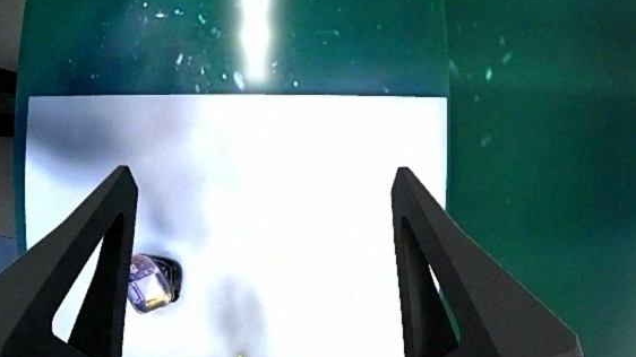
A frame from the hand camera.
Relative to my fingers, the surface at (256, 28) is on my left.
The approach-axis offset between the TCP and the surface at (256, 28) is 18.4 cm.
From the hand's current position, the surface at (539, 154) is to the right.
